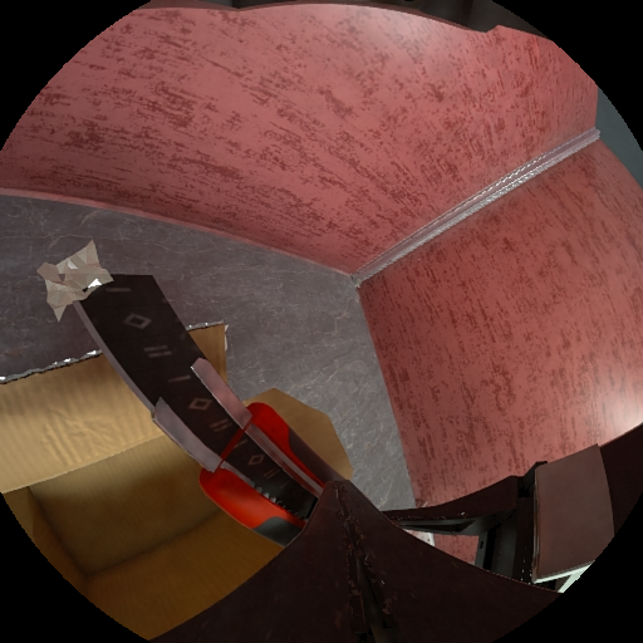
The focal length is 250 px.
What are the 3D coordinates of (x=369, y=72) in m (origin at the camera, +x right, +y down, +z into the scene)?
(0.066, -0.342, 0.217)

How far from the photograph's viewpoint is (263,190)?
399 mm

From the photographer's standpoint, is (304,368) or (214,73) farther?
(304,368)

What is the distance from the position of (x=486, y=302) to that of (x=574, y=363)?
27.4 cm

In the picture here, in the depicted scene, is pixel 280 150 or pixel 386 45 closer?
pixel 386 45

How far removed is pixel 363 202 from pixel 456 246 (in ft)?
0.952

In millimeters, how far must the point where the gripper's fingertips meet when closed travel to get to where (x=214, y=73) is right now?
403

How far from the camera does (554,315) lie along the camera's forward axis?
394 mm

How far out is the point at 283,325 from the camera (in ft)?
1.529

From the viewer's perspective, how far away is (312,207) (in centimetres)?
47.2

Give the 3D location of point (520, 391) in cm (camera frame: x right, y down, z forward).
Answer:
(46.2, 16.2, 43.7)

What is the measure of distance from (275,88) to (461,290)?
587 millimetres

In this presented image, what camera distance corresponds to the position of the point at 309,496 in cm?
7.0

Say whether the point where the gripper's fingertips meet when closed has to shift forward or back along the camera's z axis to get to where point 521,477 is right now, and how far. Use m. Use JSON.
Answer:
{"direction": "forward", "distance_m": 0.026}

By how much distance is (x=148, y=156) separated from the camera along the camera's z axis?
0.256 m

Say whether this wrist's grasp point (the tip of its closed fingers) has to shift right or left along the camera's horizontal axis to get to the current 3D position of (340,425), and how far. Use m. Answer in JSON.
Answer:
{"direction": "right", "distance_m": 0.033}

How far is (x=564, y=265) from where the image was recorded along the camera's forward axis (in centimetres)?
37.5

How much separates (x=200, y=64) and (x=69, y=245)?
0.988ft

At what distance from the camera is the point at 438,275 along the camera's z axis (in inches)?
24.19

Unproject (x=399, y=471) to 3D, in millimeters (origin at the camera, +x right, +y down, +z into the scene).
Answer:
(195, 373, 524)

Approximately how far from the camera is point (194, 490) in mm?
230

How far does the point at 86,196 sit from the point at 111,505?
0.470 m

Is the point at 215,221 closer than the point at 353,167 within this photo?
No

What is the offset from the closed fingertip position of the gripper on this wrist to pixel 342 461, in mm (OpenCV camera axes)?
(12, 57, 114)

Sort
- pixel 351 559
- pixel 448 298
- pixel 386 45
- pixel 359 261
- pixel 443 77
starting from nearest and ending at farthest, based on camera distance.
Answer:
pixel 351 559 < pixel 386 45 < pixel 443 77 < pixel 448 298 < pixel 359 261

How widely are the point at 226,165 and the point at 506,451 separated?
83.2cm

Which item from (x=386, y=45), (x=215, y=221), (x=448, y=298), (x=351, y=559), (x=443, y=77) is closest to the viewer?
(x=351, y=559)
